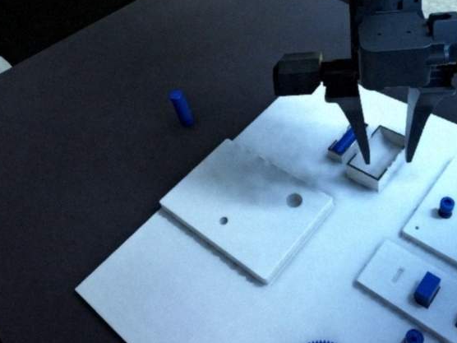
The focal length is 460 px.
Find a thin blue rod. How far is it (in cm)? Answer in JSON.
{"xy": [347, 141], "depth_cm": 49.9}
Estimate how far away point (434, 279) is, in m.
0.38
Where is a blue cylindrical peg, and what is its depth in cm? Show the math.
Pixel: (177, 95)
Edge pixels: (174, 90), (189, 126)
Apparent span = sqrt((189 - 174)^2 + (126 - 90)^2) = 39 px
True span: about 5.0 cm
Depth = focal length * true span / apparent span = 460 * 5.0 / 39 = 59.0 cm
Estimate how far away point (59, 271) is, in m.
0.46
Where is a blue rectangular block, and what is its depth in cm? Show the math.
Pixel: (432, 280)
Edge pixels: (419, 301), (435, 275)
Apparent span = sqrt((435 - 419)^2 + (301 - 275)^2) = 31 px
True span: about 2.6 cm
Depth = focal length * true span / apparent span = 460 * 2.6 / 31 = 38.6 cm
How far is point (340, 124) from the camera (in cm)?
53.5
